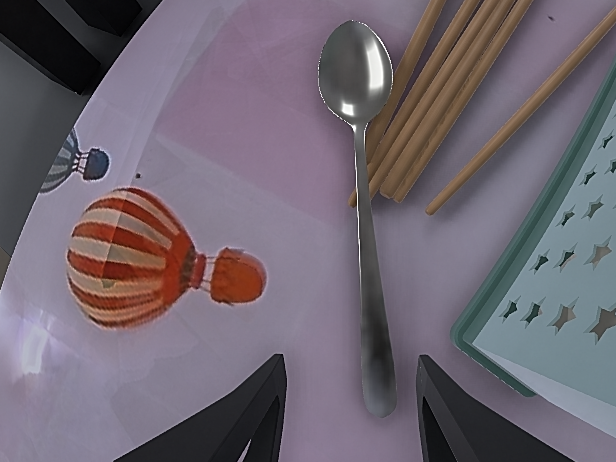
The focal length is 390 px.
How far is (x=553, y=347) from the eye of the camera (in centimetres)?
7.3

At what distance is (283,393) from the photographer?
12.6 cm

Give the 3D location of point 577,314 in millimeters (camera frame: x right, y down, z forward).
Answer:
(60, 19, 72)

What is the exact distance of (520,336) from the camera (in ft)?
0.301

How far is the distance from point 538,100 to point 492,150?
0.037 metres

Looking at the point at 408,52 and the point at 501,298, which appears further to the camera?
the point at 408,52

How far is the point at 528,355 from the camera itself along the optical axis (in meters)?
0.081

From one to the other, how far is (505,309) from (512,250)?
3.4 centimetres

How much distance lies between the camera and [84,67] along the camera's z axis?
42.4 centimetres

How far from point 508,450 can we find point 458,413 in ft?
0.062

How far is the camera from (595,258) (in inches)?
3.27

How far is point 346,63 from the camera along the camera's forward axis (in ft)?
0.526

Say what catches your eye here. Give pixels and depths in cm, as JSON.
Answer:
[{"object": "small metal teaspoon", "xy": [368, 60], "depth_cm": 15.7}, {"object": "single wooden chopstick", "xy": [532, 101], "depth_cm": 14.8}]

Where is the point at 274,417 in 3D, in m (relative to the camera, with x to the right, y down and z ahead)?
(-0.012, 0.059, 0.115)

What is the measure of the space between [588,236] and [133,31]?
21.67 inches

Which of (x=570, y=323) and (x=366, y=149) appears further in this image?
(x=366, y=149)

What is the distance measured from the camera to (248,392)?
0.097 meters

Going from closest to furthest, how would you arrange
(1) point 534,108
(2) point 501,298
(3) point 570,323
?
1. (3) point 570,323
2. (2) point 501,298
3. (1) point 534,108
